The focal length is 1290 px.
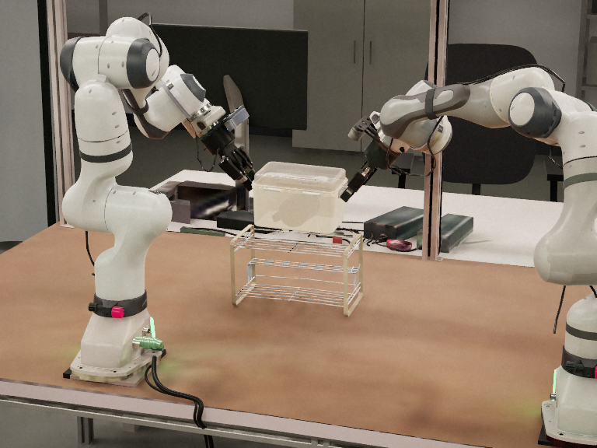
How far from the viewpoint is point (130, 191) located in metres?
2.81

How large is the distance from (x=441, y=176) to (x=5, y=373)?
1393mm

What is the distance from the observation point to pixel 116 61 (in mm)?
2705

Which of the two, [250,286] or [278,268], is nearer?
[250,286]

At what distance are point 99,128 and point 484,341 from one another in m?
1.06

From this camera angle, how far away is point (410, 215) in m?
3.95

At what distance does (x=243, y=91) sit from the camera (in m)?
4.04

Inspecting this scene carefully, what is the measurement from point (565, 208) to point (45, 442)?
2.22 metres

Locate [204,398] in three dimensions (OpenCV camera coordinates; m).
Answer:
(-0.202, 0.372, 2.744)

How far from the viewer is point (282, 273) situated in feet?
11.69

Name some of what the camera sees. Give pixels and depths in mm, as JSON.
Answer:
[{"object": "plastic storage box", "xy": [297, 192], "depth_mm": 3149}]

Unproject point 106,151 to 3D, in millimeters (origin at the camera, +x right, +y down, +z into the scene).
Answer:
(-408, -154, 2724)

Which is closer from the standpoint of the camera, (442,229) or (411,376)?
(411,376)

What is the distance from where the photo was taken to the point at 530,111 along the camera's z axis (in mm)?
2616

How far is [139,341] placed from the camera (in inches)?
111.97

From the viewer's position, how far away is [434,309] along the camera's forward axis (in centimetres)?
329.6

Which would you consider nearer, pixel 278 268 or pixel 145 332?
pixel 145 332

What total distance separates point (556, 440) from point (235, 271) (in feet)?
4.20
